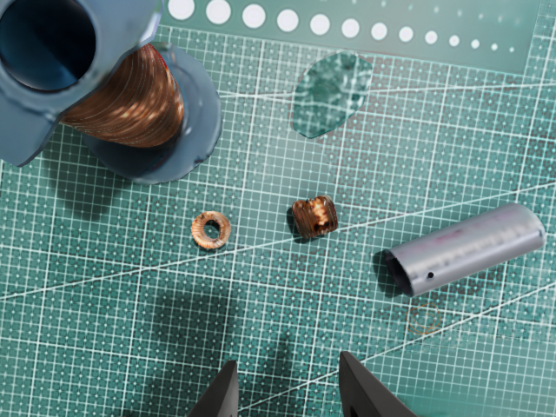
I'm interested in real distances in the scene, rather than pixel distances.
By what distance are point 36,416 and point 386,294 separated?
8.06 inches

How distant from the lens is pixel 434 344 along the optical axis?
168 mm

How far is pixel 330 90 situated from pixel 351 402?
0.454 feet

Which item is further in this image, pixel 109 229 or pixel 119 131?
pixel 109 229

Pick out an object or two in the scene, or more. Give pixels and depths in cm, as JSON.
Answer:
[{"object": "copper coil", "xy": [219, 219], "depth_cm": 15.0}, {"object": "grey tube", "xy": [443, 252], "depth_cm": 14.1}]

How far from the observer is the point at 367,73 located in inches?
6.24

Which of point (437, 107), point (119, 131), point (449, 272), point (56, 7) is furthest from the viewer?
point (437, 107)

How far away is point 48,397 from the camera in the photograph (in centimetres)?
16.6

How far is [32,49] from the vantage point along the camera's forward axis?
0.340 ft

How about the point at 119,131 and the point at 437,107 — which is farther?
the point at 437,107

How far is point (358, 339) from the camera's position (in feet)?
0.549

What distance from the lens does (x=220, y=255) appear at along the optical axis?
0.542ft

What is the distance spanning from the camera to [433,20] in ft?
0.514

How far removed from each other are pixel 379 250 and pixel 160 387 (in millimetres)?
143

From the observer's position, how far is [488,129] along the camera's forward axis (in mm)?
163

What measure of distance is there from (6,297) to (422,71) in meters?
0.255

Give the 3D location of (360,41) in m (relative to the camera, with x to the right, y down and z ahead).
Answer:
(0.043, -0.088, 0.159)

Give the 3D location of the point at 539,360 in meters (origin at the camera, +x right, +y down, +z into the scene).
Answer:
(0.145, 0.085, 0.169)
